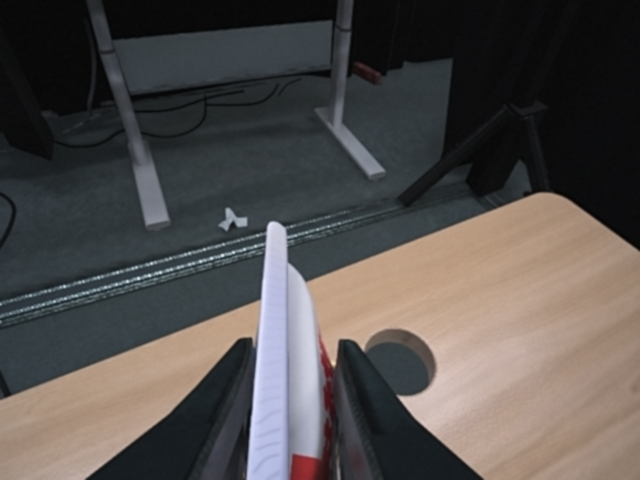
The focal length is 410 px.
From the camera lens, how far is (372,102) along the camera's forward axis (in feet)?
6.208

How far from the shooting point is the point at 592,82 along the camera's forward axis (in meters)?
1.258

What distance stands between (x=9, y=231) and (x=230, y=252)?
633mm

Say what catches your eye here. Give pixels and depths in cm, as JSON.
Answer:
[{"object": "white toothpaste tube", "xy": [273, 440], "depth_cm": 6.5}]

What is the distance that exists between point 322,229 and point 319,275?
151 mm

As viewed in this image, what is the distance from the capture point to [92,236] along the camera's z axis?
1184 millimetres

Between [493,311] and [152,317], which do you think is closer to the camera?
[493,311]

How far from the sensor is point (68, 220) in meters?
1.221

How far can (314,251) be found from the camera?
3.971 feet

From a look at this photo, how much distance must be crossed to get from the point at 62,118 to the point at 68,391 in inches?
66.39

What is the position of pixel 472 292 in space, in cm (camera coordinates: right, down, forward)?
(12.0, 4.1, 32.4)

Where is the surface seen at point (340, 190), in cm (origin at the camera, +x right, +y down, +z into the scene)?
(7.1, -17.1, 142.1)

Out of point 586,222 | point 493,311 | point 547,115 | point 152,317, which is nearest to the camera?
point 493,311

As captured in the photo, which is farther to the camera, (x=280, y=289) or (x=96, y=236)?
(x=96, y=236)

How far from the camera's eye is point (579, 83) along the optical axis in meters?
1.306

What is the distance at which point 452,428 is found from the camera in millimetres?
251

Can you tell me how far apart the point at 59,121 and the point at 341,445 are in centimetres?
187.1

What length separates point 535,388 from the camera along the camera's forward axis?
27.2 cm
